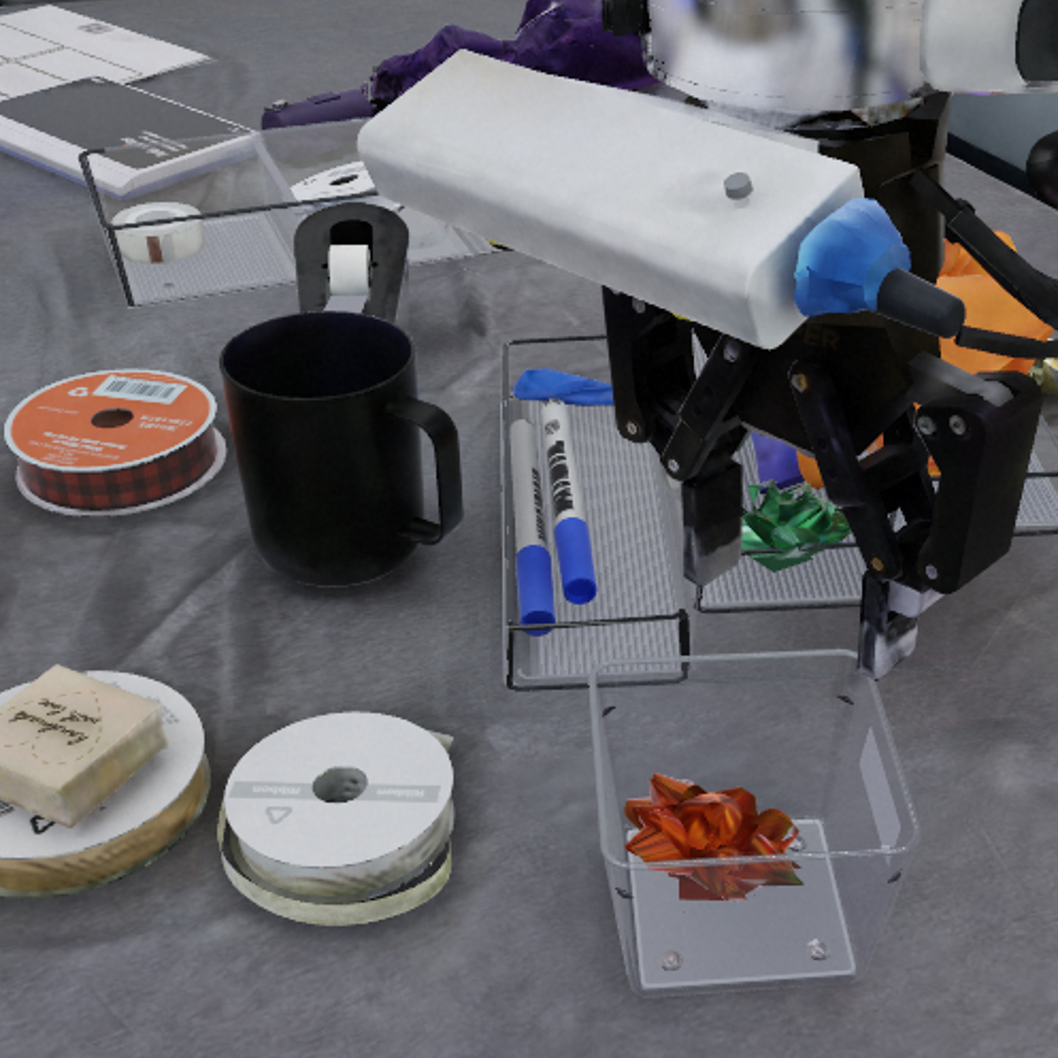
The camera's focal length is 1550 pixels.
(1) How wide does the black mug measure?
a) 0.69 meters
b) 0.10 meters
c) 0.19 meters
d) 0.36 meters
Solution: b) 0.10 meters
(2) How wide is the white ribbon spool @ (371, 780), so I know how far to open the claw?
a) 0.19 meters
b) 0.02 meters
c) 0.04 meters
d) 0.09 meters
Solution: d) 0.09 meters
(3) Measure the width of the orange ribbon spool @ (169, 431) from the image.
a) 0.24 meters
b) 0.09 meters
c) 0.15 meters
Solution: b) 0.09 meters
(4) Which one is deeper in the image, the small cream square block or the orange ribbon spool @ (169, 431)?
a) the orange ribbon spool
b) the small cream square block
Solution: a) the orange ribbon spool
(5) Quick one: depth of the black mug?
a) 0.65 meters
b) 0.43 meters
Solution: a) 0.65 meters
